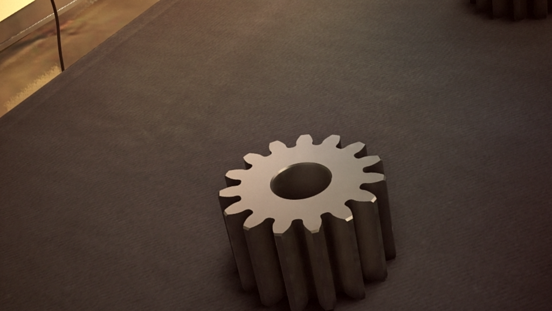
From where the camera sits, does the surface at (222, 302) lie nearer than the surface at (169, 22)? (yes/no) yes
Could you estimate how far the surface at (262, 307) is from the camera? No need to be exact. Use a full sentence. The range from the camera to the surface at (262, 307) is 24 cm.
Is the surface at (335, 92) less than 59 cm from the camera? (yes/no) yes
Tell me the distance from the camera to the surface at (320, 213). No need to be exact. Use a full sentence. The surface at (320, 213) has a depth from the camera of 23 cm.
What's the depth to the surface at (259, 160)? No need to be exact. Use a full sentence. Looking through the camera, the surface at (259, 160) is about 25 cm away.
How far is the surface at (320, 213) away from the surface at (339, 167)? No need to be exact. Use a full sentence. In the real scene, the surface at (320, 213) and the surface at (339, 167) are separated by 2 cm, point to point.
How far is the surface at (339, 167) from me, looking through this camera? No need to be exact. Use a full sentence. The distance between the lens and the surface at (339, 167) is 24 cm.
